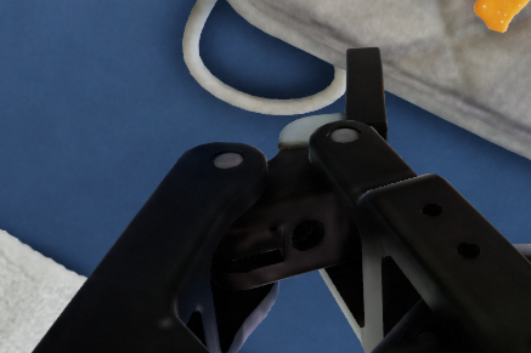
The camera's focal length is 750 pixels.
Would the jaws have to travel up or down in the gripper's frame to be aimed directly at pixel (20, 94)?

down

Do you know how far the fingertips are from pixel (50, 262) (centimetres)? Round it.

18

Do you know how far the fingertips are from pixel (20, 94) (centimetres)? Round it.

16

